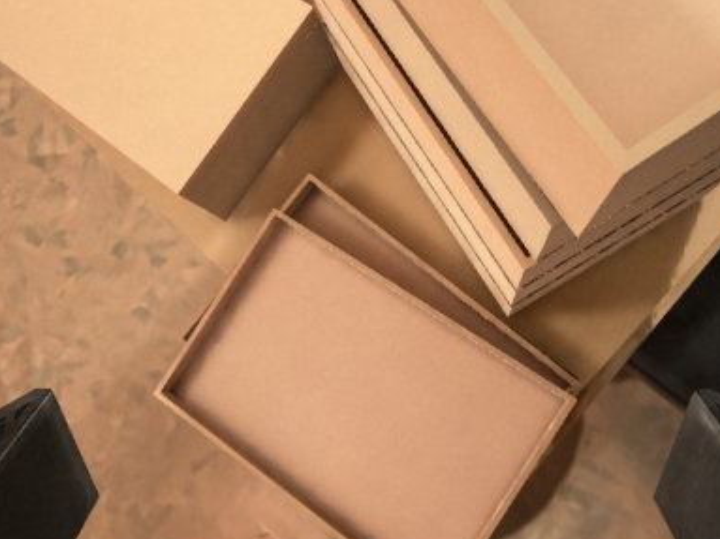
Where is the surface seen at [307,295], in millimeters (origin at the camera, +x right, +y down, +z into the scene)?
(-55, 29, 565)

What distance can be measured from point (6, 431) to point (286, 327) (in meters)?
0.484

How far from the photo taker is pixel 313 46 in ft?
1.944

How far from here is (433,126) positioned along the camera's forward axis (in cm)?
35.2

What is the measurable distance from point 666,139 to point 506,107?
0.252 feet

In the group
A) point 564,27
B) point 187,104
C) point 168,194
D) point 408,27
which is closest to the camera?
point 564,27

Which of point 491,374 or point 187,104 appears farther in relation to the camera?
point 187,104

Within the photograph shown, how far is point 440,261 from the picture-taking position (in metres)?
0.583

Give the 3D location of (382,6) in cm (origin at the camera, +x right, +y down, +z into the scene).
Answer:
(1.3, -14.9, 31.4)

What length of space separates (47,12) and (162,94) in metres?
0.186

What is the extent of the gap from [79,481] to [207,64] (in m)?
0.549

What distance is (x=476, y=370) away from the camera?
511mm

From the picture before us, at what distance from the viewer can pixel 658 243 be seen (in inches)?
21.06

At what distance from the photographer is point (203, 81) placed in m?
0.570

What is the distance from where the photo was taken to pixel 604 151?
16.4 centimetres

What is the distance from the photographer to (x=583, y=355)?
0.532 metres

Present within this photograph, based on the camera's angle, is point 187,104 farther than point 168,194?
No

